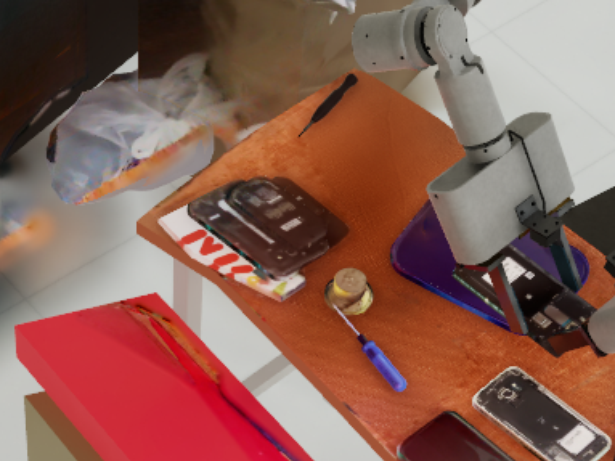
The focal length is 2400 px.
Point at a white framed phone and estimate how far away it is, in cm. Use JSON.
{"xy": [572, 437], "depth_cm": 250.6}
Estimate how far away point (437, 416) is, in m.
2.519
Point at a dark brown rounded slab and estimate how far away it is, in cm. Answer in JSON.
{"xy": [285, 216], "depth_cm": 267.2}
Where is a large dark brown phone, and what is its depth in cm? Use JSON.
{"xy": [230, 217], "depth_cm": 267.9}
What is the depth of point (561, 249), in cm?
251.5
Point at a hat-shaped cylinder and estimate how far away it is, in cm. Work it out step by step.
Pixel: (344, 288)
Opposite edges: (324, 291), (372, 291)
Span in pixels = 372 - 324 = 48 px
Real span ≈ 5.2 cm
Depth = focal length · real span / span in pixels = 2400 · 5.2 / 48 = 260.0 cm
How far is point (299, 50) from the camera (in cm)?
318.8
